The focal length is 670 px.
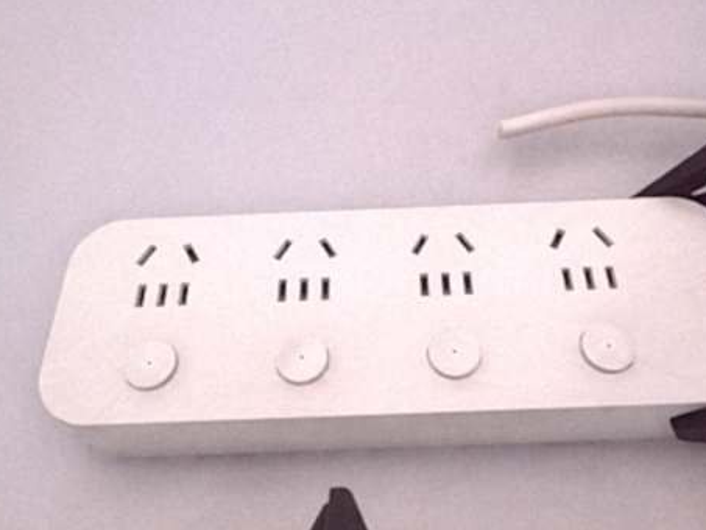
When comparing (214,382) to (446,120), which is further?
(446,120)

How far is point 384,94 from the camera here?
0.281m

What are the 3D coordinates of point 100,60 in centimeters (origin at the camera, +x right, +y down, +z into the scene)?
(-11.3, -9.2, 30.3)

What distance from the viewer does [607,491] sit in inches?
7.61

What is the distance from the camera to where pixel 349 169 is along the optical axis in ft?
0.858

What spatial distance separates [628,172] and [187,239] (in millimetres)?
165

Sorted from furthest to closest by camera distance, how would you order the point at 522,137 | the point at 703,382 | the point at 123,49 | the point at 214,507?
the point at 123,49 > the point at 522,137 > the point at 214,507 > the point at 703,382

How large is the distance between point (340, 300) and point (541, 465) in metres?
0.077

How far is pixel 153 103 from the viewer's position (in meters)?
0.287

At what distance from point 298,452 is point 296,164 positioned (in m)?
0.113

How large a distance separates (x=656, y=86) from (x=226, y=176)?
0.181 meters

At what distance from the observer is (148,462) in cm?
20.8

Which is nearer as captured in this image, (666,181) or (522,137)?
(666,181)

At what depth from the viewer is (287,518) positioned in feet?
0.644

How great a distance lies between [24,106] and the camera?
291 millimetres

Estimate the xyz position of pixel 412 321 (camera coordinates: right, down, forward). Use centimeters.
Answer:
(1.7, 1.6, 19.1)

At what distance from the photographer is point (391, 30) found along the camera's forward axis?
0.302 m
